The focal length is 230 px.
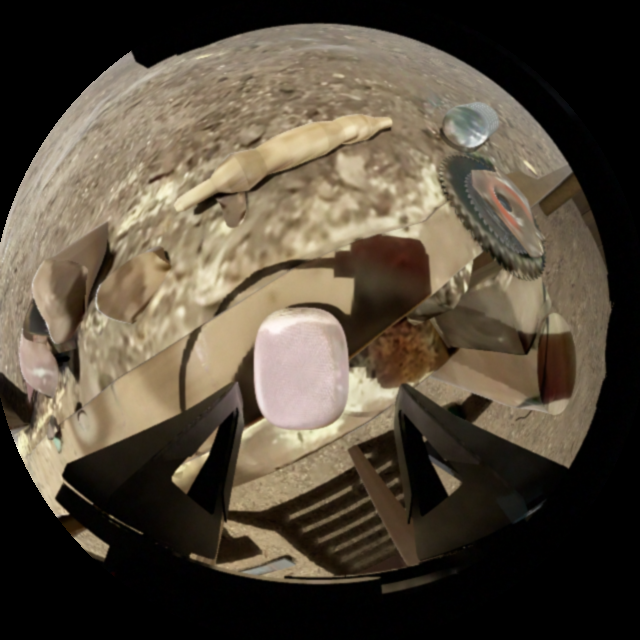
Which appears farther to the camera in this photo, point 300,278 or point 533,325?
point 533,325

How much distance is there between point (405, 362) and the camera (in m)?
0.289

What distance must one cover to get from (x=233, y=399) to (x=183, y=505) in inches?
1.96

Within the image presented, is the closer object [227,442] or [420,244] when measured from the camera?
[227,442]

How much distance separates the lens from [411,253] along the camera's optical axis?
0.157m

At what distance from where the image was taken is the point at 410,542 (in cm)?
19.9

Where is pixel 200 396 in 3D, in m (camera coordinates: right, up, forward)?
(-0.073, -0.047, 0.121)

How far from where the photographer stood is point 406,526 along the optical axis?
9.20 inches

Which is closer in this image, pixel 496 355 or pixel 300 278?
pixel 300 278

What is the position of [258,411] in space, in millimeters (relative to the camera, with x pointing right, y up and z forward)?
(-36, -54, 123)

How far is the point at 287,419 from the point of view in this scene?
0.100 metres

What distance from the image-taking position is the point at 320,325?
110mm

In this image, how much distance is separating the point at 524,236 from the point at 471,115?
168 mm

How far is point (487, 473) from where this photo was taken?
34 mm

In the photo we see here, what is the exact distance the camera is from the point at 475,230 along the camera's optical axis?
16.7 centimetres

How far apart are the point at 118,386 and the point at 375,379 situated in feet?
0.908
